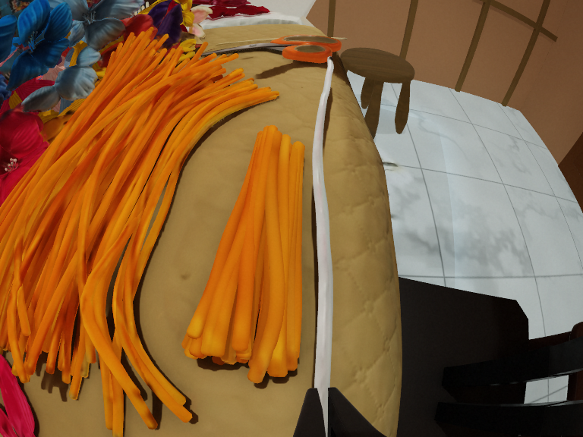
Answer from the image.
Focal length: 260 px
The blue flower at (55, 45) and the orange strands at (3, 266) sit about 8.7 inches from each other.
Of the pair the blue flower at (55, 45) and the orange handled scissors at (323, 46), the one farther out is the orange handled scissors.
Along the camera's viewing axis, point (318, 205) is 4.6 inches out.
A straight line from the thin white rod at (316, 158) to point (337, 390) would be 4.2 inches long.
The distance between the lens and the thin white rod at (316, 158) is 5.2 inches.
Between point (337, 390) and point (231, 278), the more distant from the lens is point (231, 278).
